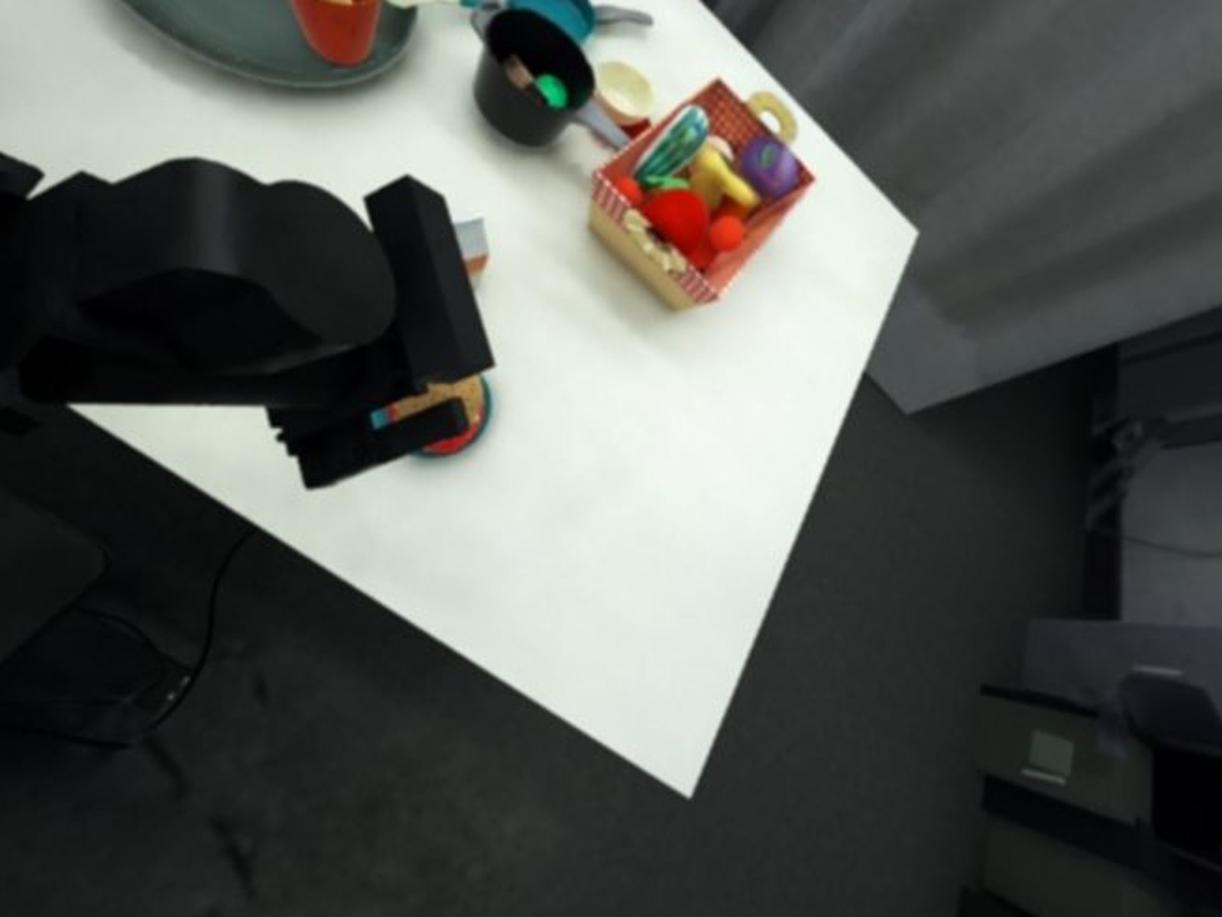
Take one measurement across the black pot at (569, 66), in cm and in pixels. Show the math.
True span ≈ 13.2 cm
Edge pixels: (481, 113), (585, 57)
Span in the image = √((585 - 481)² + (113 - 57)²) = 118 px
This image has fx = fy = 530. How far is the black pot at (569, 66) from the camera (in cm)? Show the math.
Distance = focal length · true span / span in the image = 530 · 13.2 / 118 = 59.3 cm
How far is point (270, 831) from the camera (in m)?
0.891
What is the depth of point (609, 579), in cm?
50.8
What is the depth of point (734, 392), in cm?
64.7
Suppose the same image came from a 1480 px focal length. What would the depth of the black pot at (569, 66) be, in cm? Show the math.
Distance = focal length · true span / span in the image = 1480 · 13.2 / 118 = 165.6 cm
